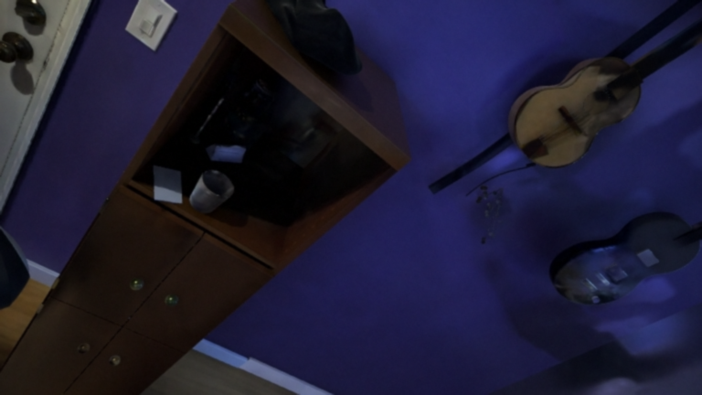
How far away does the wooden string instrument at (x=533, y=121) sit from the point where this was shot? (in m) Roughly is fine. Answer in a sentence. I'd estimate 0.89 m.
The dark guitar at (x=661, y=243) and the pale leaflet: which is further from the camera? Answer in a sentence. The farther one is the dark guitar.
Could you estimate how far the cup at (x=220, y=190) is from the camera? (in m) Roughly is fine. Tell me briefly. Somewhere near 0.76 m.
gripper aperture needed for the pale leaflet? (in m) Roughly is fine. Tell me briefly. Something like 0.05 m.
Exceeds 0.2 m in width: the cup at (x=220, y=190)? No
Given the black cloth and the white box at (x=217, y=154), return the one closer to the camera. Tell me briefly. Should be the black cloth.
